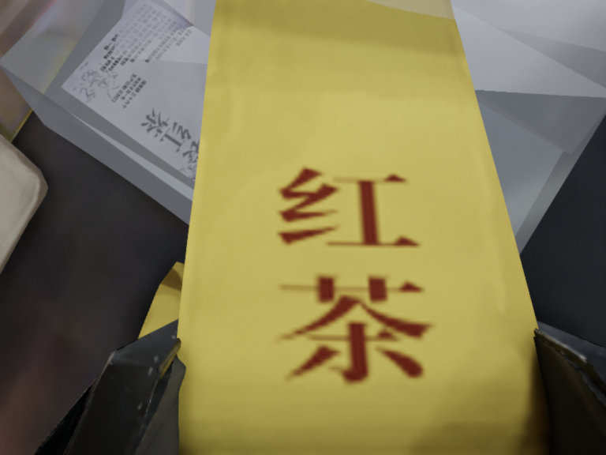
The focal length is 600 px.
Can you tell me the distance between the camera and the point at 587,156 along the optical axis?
32.8cm

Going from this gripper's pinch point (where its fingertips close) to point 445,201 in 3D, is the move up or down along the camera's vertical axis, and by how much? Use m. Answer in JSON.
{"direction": "up", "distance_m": 0.023}

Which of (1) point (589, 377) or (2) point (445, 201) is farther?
(2) point (445, 201)

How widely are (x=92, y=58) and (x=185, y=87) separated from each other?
0.047 metres

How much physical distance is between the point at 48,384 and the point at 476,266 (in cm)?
24.7

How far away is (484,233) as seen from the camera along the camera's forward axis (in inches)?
4.09

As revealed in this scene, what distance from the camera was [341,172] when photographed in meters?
0.110

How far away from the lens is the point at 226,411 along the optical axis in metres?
0.084

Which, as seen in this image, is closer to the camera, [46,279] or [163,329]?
[163,329]

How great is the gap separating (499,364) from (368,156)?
4.5 cm

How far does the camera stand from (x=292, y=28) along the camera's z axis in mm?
137

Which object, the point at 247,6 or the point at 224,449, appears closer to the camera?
the point at 224,449

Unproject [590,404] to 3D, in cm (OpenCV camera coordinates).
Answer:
(3.5, 2.1, 7.3)

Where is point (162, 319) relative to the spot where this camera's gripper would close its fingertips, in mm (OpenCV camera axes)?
(-73, 24, 167)

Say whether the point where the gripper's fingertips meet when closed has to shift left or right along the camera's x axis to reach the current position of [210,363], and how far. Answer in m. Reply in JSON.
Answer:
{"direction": "left", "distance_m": 0.022}

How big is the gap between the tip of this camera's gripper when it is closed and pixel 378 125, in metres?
0.041

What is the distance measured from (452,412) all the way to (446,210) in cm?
3.6

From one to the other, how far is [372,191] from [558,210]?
0.242 meters

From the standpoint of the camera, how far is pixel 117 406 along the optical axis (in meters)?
0.068

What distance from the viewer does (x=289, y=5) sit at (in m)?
0.143

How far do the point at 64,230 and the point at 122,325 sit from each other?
0.198 feet

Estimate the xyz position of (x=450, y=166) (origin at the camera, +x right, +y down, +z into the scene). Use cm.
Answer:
(2.8, -1.2, 11.3)

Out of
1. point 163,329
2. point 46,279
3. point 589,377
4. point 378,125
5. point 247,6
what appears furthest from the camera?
point 46,279

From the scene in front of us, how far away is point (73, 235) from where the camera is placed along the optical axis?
309 millimetres

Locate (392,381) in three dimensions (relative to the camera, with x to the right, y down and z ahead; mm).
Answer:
(13, 22, 87)

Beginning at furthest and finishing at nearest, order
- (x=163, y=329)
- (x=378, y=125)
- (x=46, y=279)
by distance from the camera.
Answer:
(x=46, y=279) → (x=378, y=125) → (x=163, y=329)

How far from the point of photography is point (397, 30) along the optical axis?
0.460 ft
